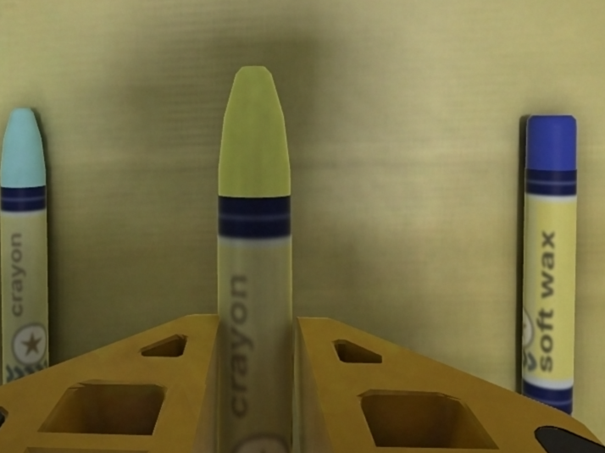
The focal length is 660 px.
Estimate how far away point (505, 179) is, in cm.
15.3
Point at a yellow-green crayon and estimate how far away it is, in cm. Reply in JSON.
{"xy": [244, 374], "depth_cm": 8.7}
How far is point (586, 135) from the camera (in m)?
0.151
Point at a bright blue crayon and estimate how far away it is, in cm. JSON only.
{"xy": [555, 222], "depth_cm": 14.2}
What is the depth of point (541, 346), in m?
0.145
